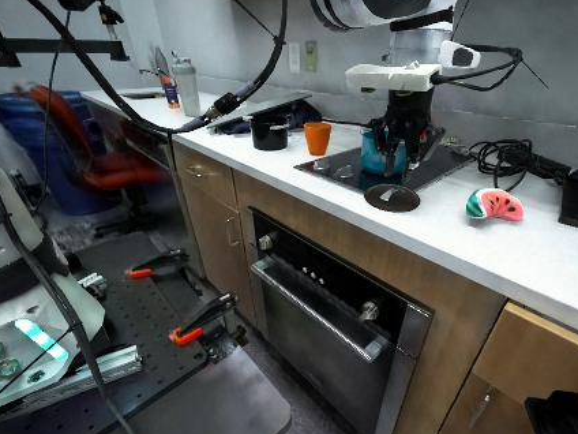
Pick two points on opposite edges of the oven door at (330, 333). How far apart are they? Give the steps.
Physical span ≈ 59.7 cm
Edges: (250, 253), (403, 406)
Span in pixels = √((403 − 250)² + (406 − 253)²) = 216 px
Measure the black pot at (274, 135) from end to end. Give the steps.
Physical span ≈ 10.4 cm
Edges: (251, 133), (287, 133)
Span in pixels = 287 − 251 = 36 px
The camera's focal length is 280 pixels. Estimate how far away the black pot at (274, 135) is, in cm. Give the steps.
Distance from the camera = focal length × physical span ÷ span in pixels = 280 × 10.4 ÷ 36 = 80.9 cm
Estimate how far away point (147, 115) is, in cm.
127.3
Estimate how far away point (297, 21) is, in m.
1.22
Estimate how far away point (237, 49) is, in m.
1.57
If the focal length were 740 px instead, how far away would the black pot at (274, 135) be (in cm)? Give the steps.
Distance from the camera = focal length × physical span ÷ span in pixels = 740 × 10.4 ÷ 36 = 213.8 cm
